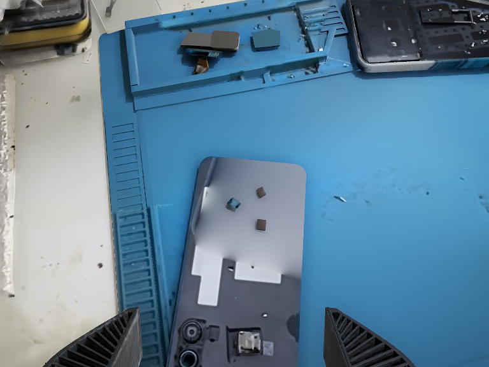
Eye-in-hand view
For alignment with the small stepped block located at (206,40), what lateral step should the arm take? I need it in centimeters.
left by 3.0 centimeters

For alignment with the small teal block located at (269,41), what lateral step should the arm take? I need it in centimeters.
right by 1.9 centimeters

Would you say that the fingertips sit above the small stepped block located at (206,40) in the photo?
no

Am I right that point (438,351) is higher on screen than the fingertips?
no

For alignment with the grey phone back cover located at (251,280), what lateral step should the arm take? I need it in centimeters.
right by 0.4 centimeters

